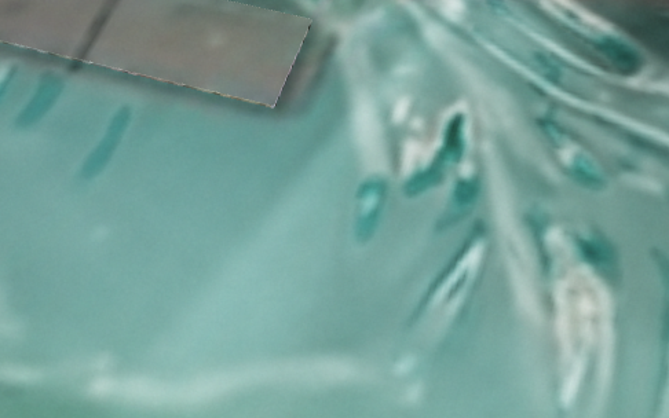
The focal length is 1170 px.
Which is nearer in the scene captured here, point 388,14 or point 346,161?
point 346,161

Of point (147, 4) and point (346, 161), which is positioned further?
point (147, 4)

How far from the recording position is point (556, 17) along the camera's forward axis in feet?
1.19

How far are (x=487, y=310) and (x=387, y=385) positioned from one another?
34 mm

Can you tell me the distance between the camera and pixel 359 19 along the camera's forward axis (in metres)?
0.36

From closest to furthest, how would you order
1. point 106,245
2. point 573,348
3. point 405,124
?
point 573,348, point 106,245, point 405,124

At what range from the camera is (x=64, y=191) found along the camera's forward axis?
326 mm

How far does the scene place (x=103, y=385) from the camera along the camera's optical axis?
0.29 metres

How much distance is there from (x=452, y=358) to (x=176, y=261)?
77mm

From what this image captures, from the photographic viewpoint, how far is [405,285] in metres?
0.31

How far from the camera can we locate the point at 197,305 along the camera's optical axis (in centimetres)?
30.3

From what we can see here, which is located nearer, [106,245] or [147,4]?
[106,245]

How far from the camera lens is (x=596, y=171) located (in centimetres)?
32.7

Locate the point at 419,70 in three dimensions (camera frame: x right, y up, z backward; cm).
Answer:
(2.5, 4.1, -35.0)

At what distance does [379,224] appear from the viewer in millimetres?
317

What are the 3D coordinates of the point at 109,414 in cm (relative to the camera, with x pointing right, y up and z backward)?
(-5.5, -5.1, -28.5)

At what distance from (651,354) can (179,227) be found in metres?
0.13

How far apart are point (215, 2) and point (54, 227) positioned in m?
0.09

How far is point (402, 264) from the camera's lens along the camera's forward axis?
310 mm

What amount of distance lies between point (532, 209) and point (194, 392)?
10.4 centimetres

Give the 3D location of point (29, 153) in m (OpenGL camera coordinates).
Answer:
(-0.088, 0.016, -0.334)

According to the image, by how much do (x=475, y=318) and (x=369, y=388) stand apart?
34 mm

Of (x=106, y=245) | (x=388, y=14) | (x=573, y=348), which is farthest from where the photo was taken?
(x=388, y=14)
